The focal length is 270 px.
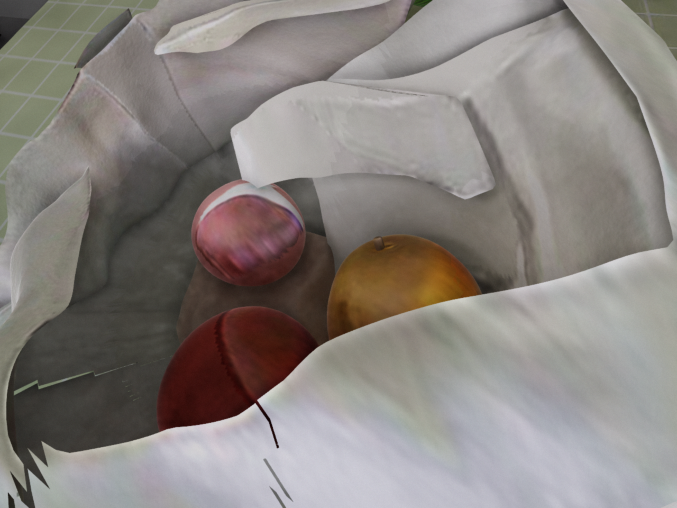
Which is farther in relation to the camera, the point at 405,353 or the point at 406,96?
the point at 406,96

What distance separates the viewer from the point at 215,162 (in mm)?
168

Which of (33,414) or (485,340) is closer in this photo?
(485,340)

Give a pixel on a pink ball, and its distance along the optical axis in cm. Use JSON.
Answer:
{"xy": [237, 252], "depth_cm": 9.7}

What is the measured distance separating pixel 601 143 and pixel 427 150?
0.035m

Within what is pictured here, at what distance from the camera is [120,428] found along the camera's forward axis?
103 millimetres

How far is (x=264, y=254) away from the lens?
0.328 ft

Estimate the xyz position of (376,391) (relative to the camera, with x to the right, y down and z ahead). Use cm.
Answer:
(0.4, 1.6, 3.1)

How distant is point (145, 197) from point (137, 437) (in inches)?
4.15

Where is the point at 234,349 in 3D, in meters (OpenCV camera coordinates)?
(-0.028, 0.026, 0.073)

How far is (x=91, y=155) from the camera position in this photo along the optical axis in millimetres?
103

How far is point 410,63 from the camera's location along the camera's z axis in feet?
0.283

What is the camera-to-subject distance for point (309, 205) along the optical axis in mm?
157

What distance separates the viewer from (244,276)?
0.104 meters

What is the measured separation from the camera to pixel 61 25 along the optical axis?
297 mm

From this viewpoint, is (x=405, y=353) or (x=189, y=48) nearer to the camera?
(x=405, y=353)

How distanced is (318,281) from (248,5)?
10.1 cm

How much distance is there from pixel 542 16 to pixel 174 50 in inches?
4.10
